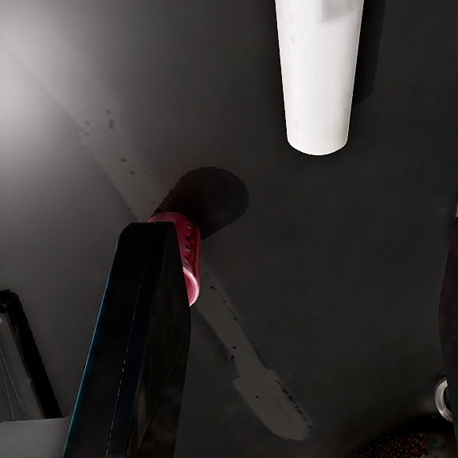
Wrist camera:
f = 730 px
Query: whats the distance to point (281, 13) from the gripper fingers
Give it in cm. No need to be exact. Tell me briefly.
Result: Straight-line range from the fingertips to point (281, 13): 5 cm.
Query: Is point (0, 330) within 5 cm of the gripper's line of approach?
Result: No
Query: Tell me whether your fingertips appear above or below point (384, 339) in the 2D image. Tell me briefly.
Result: In the 2D image, the fingertips are above point (384, 339).
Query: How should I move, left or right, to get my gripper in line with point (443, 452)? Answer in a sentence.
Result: With the gripper as reference, point (443, 452) sits to the right.
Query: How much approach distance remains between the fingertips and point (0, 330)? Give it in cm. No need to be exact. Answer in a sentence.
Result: Point (0, 330) lies ahead of the gripper tips, along the gripper axis, by 5 cm.
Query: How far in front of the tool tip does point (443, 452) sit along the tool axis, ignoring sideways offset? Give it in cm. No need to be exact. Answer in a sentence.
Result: Along the tool axis, point (443, 452) sits beyond the tool tip by 4 cm.
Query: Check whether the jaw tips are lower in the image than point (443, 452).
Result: No.
